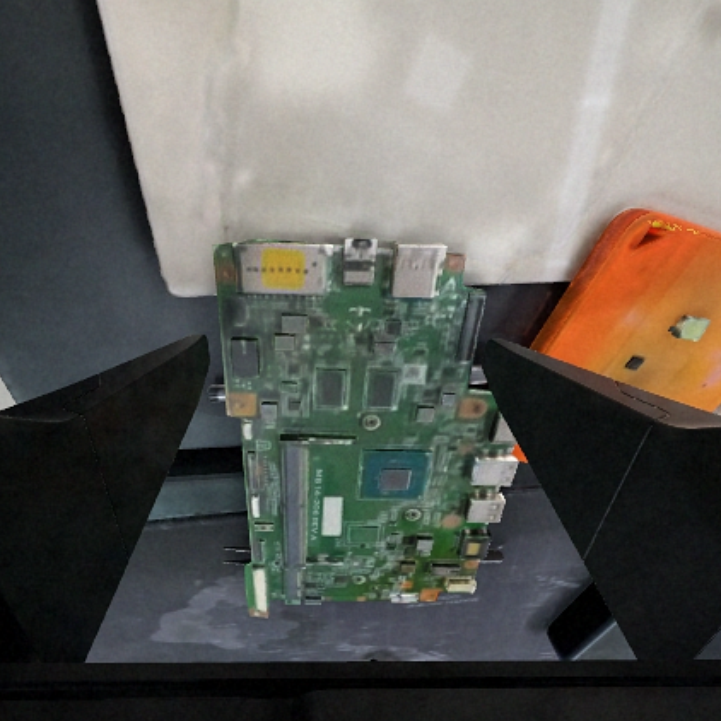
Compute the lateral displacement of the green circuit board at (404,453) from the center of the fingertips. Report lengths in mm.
Right 24 mm.
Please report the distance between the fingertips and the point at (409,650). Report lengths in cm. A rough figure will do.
Approx. 25 cm.
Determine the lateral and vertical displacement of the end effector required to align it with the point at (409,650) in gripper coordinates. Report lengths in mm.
Right 49 mm, down 240 mm.
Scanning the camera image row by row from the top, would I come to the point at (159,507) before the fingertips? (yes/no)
No.
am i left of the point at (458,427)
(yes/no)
Yes.
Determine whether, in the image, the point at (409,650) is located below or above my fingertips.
Below.
